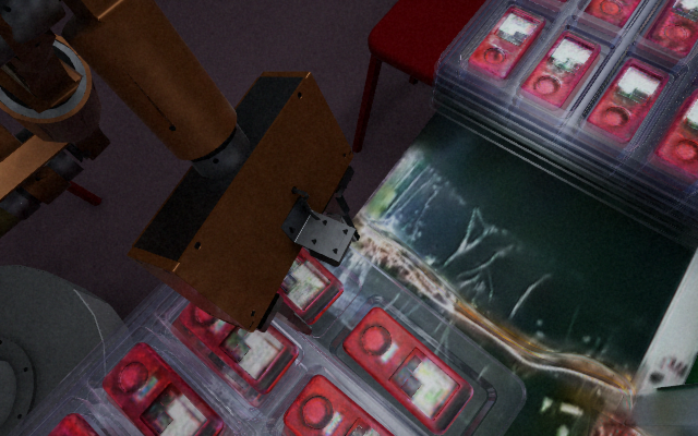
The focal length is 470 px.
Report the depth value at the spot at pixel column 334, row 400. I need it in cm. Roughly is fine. 40 cm
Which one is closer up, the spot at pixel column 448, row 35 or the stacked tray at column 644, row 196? The stacked tray at column 644, row 196
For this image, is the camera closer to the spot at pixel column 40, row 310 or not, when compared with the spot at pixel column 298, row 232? Nope
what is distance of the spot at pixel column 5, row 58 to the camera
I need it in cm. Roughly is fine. 19 cm
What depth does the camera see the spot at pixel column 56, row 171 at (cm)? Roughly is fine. 46 cm
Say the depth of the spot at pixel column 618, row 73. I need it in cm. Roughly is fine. 56 cm
